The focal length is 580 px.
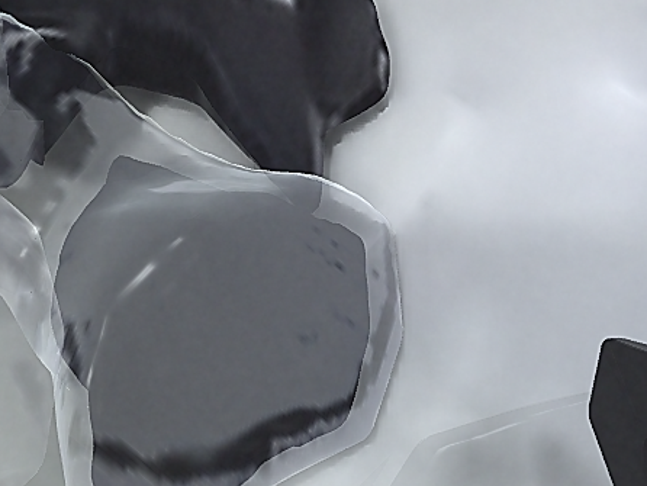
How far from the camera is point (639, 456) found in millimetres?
75

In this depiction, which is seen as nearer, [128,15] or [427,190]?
[128,15]

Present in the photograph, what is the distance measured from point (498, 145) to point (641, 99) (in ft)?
0.17

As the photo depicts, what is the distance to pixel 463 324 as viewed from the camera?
7.27 inches

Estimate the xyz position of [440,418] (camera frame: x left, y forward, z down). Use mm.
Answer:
(-36, 179, 54)

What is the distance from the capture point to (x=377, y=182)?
0.20 meters

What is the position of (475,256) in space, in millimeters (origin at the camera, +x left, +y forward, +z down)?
(-49, 189, 4)

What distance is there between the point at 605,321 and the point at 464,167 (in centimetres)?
6.6

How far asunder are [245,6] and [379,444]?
13.8cm

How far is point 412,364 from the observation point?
0.598 feet

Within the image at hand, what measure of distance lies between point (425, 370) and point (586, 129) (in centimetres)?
9.9

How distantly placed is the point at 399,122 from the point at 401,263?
0.05 metres

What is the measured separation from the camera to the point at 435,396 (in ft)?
0.59

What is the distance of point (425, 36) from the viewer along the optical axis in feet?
0.67

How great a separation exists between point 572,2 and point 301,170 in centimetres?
11.7

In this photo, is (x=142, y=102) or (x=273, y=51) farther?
(x=142, y=102)

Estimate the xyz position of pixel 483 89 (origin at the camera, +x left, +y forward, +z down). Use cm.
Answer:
(-5.6, 20.1, -5.3)

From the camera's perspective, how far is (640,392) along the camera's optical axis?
75mm

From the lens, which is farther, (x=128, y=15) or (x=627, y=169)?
(x=627, y=169)

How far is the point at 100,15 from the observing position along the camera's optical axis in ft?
0.56

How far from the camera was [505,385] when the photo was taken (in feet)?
0.59
